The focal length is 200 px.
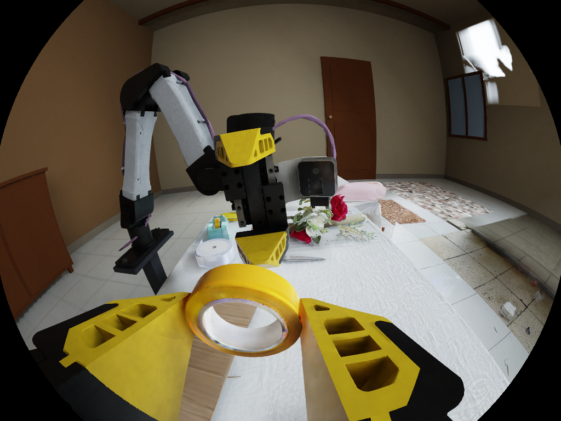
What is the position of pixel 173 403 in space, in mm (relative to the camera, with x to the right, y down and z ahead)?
(-41, 75, 42)

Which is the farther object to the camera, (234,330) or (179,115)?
(179,115)

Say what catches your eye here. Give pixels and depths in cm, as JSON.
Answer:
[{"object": "orange tape roll", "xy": [228, 279], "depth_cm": 6.3}, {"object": "white roll", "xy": [215, 248], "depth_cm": 40.7}]

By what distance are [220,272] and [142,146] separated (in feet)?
1.326

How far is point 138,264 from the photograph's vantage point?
36.4 cm

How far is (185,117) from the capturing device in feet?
0.910

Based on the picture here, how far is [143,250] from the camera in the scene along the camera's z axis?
1.333ft

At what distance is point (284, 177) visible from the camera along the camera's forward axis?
242 millimetres

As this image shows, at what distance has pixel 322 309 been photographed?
2.63 inches

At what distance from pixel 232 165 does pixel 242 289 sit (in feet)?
0.324

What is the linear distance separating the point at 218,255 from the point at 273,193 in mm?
219

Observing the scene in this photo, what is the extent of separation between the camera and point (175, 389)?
0.047 m

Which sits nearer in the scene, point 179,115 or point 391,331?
point 391,331

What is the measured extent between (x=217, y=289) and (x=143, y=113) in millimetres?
406

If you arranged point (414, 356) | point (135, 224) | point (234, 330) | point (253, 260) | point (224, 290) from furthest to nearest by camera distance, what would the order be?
point (135, 224) > point (253, 260) > point (234, 330) > point (224, 290) > point (414, 356)

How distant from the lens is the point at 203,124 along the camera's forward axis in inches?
11.85

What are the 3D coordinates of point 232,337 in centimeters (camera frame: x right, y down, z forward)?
(-2.3, 5.9, 7.8)

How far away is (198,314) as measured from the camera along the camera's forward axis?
0.066 metres
